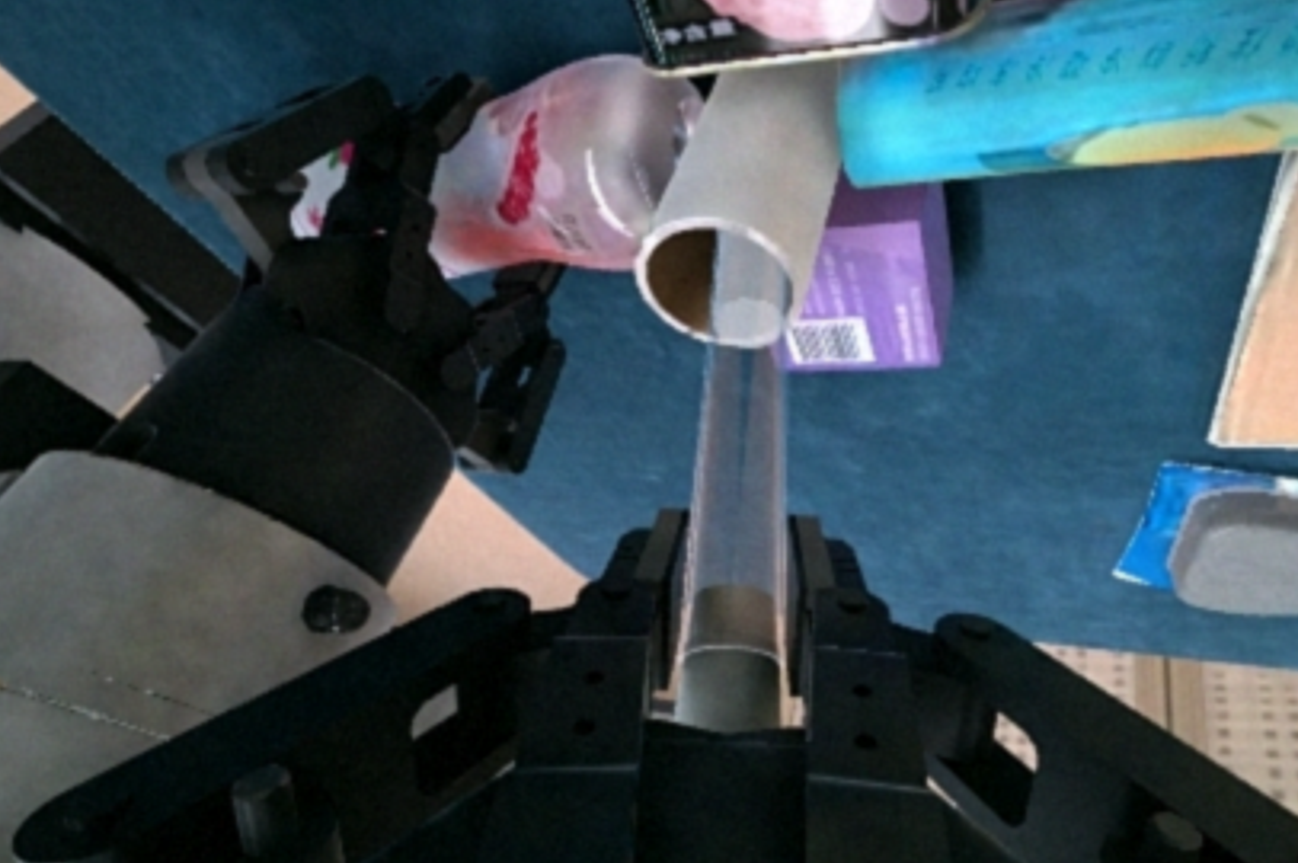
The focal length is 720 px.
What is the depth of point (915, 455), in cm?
40.4
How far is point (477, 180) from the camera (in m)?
0.242
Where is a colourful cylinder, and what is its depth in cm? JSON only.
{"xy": [1213, 49], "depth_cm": 17.0}
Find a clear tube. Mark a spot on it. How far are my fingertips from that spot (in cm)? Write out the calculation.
Where the fingertips would meet: pixel (736, 567), depth ≈ 15.4 cm
Clear tube: pixel (743, 423), depth ≈ 15.4 cm
Forward = object depth - fingertip depth = 15.4 - 15.4 = 0.0 cm
Right of the fingertips ≈ 0.1 cm
Down from the fingertips ≈ -3.1 cm
Total distance = √(forward² + right² + down²) = √(0.0² + 0.1² + (-3.1)²) = 3.1 cm
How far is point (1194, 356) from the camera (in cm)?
29.7
